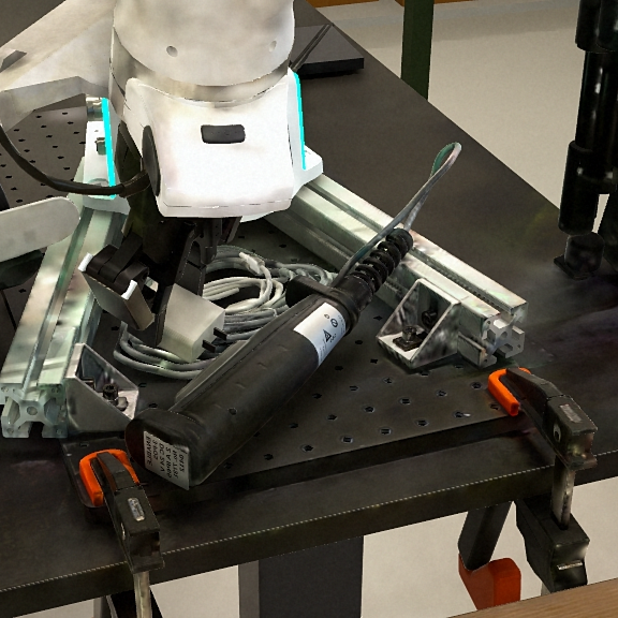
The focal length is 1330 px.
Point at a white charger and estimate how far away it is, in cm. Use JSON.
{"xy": [185, 330], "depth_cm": 79.6}
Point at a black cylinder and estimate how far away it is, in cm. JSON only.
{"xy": [298, 335], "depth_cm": 82.3}
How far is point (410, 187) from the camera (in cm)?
114.9
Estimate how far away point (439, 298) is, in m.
0.88
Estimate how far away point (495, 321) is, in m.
0.88
